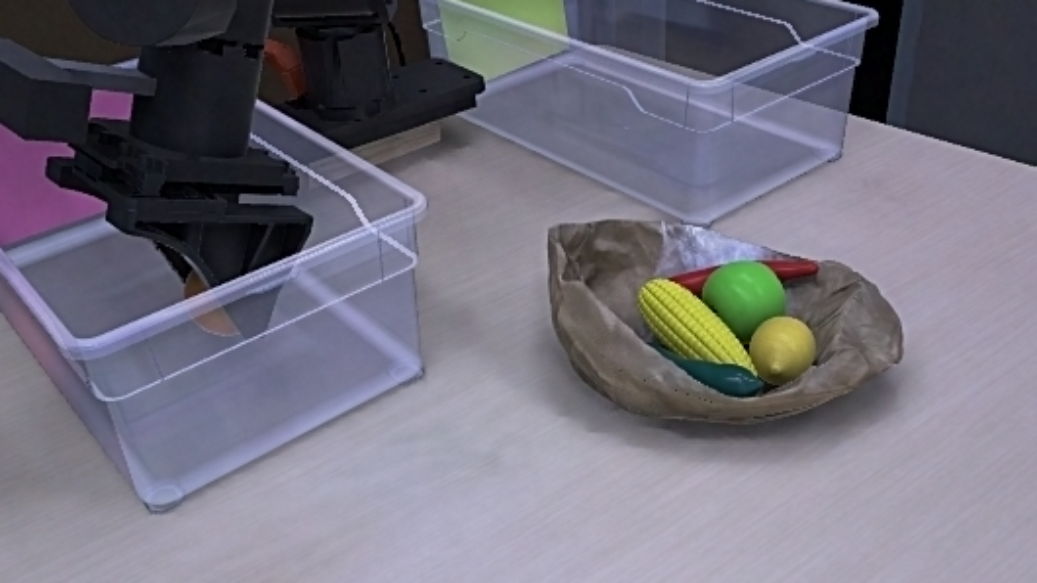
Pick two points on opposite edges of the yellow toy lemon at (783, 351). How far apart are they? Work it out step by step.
Actual span ≈ 3.2 cm
Edges: (749, 351), (815, 351)
Span in the image = 815 − 749 = 66 px
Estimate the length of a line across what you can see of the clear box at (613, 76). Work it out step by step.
Actual span ≈ 33.0 cm
Edges: (426, 32), (844, 132)
Span in the image = √((844 − 426)² + (132 − 32)²) = 430 px
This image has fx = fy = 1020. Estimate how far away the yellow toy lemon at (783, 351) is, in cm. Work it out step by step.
Distance from the camera = focal length × actual span ÷ span in the image = 1020 × 3.2 ÷ 66 = 49.5 cm
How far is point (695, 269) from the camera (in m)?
0.60
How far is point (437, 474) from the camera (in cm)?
49.0
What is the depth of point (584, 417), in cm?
51.9
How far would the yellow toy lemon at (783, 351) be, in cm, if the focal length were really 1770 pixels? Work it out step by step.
Distance from the camera = focal length × actual span ÷ span in the image = 1770 × 3.2 ÷ 66 = 85.8 cm
